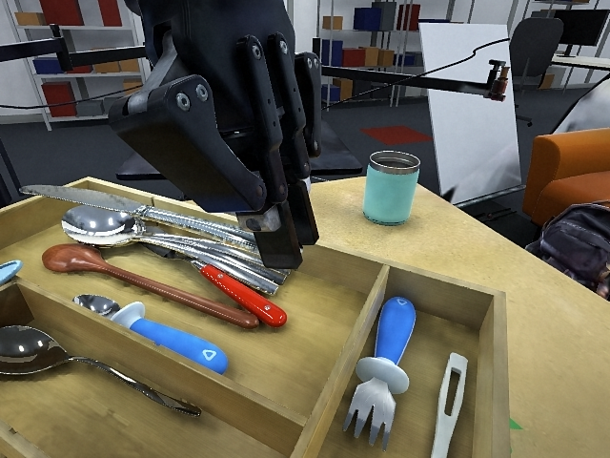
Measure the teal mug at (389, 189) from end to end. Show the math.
Actual size ≈ 14.1 cm
Opposite edges: (382, 224), (397, 151)
Size in the image = √((397 − 382)² + (224 − 151)²) = 75 px
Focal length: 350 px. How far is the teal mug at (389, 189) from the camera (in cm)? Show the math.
Distance = focal length × actual size / size in the image = 350 × 14.1 / 75 = 65.8 cm
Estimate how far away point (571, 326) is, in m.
0.433
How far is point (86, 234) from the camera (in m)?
0.345
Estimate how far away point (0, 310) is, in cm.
23.8
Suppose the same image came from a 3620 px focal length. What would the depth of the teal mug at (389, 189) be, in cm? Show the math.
Distance = focal length × actual size / size in the image = 3620 × 14.1 / 75 = 680.6 cm
